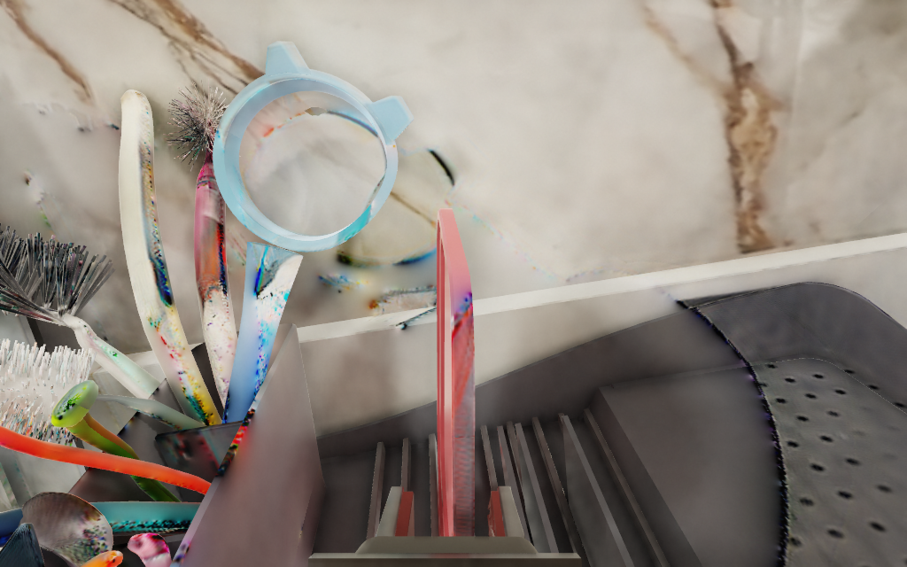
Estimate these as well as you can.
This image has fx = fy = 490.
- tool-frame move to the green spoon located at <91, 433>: left by 5.3 in; up by 0.3 in; forward by 1.6 in
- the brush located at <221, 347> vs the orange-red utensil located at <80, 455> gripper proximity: the orange-red utensil
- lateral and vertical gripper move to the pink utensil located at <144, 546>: left by 4.5 in; down by 1.3 in
